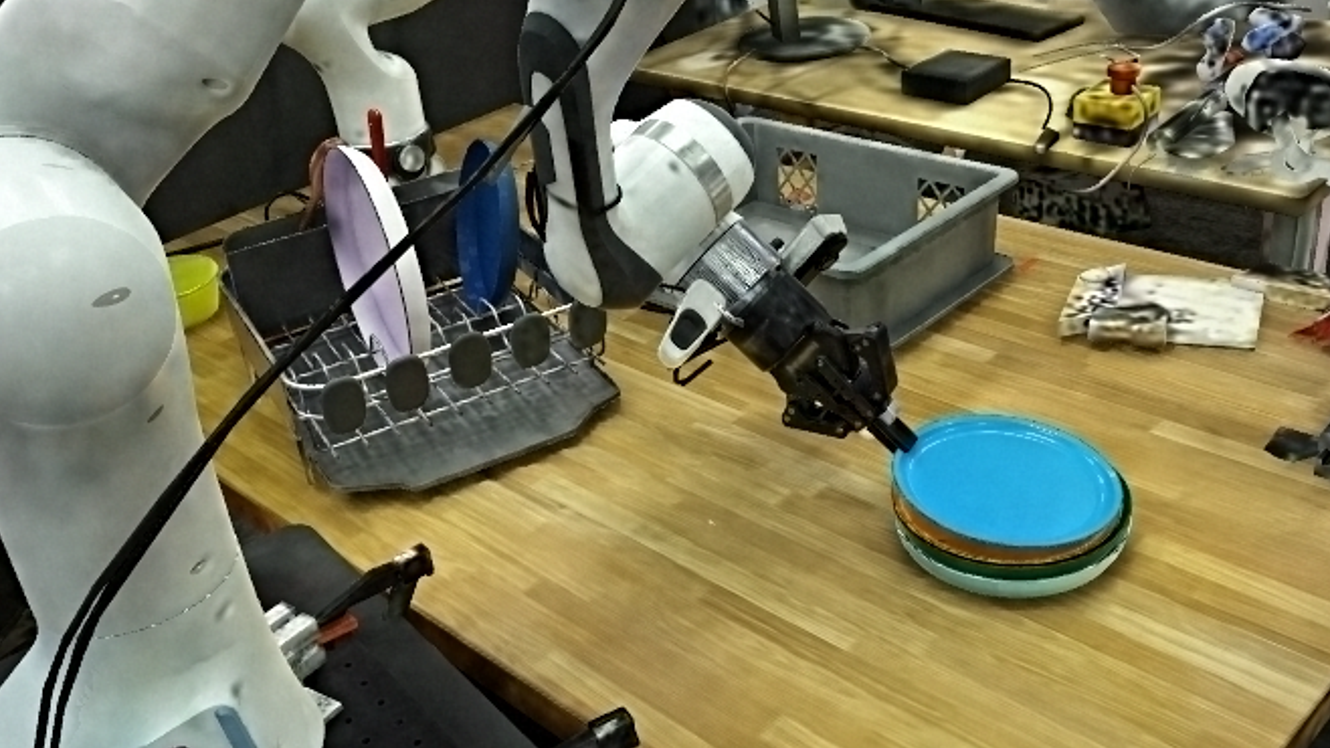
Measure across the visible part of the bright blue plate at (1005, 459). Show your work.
Real size ≈ 17.6 cm
Opposite edges: (893, 458), (1121, 503)
Size in pixels = √((1121 - 893)² + (503 - 458)²) = 232 px
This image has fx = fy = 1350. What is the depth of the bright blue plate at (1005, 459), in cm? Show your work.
Distance from the camera = focal length × real size / size in pixels = 1350 × 17.6 / 232 = 102.4 cm
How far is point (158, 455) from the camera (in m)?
0.660
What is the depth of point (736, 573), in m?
1.098
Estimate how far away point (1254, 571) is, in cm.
102.5
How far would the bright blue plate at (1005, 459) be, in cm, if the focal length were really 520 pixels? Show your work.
Distance from the camera = focal length × real size / size in pixels = 520 × 17.6 / 232 = 39.4 cm
